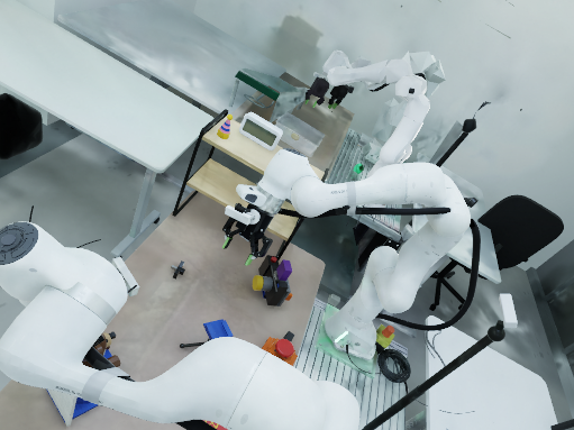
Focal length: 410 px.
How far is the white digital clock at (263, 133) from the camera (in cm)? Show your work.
Real span ~ 13.4 cm
Edge pixels: (242, 120), (278, 142)
Span in the image = sqrt((278 - 242)**2 + (142 - 120)**2) = 42 px
Depth = focal length * real span / span in the image = 410 * 13.4 / 42 = 130.8 cm
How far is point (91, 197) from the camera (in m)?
2.51
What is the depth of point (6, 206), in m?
2.20
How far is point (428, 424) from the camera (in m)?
1.41
